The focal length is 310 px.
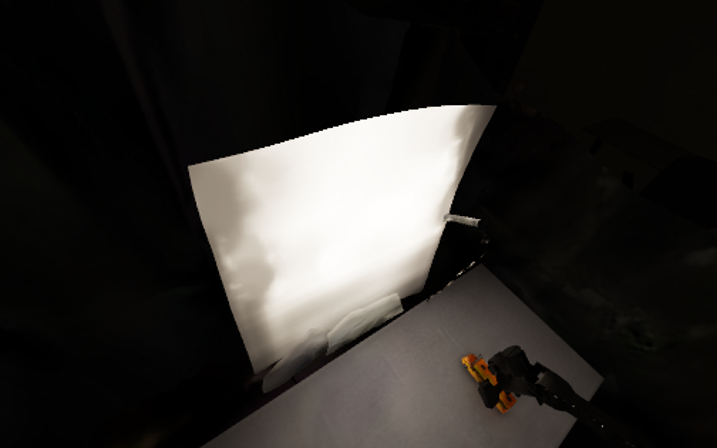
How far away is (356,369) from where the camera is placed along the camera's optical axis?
103.4 centimetres

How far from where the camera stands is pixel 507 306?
1.233 m

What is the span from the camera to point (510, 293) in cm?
127.7

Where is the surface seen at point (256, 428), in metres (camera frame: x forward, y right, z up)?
(0.914, -0.271, -0.563)

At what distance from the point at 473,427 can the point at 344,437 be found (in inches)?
15.19

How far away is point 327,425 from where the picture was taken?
0.924m

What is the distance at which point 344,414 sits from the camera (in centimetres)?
94.5

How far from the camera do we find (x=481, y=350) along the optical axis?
1.100 m

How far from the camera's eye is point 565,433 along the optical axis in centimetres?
93.6

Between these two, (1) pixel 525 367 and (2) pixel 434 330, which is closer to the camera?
(1) pixel 525 367

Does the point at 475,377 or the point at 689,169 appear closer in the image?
the point at 475,377

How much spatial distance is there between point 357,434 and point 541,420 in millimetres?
585

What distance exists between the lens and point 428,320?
1167 millimetres

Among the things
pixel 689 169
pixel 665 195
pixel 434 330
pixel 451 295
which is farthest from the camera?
pixel 665 195

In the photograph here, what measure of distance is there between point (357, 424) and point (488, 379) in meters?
0.429

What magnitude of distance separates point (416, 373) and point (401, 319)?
7.52 inches

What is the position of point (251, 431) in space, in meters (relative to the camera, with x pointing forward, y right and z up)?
(0.909, -0.285, -0.567)

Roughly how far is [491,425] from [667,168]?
2.022 metres

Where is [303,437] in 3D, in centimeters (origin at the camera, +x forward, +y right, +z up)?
(90.4, -14.3, -59.0)

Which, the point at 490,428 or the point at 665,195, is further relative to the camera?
the point at 665,195

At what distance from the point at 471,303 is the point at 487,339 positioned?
5.80 inches

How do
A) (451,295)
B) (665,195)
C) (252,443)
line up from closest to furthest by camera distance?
(252,443) → (451,295) → (665,195)

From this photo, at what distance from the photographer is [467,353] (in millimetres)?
1090
